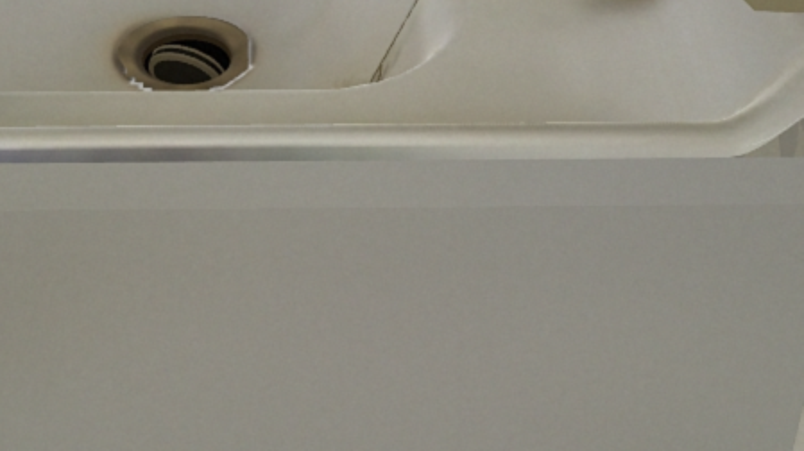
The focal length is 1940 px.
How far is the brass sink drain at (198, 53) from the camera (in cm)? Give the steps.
Real size: about 6.4 cm
Edges: (118, 53), (248, 53)
Size in the image = 248 - 118 = 130 px
Depth = focal length * real size / size in the image = 1940 * 6.4 / 130 = 95.5 cm
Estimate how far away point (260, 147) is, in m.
0.62
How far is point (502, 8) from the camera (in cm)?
75.4
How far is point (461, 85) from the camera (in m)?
0.71
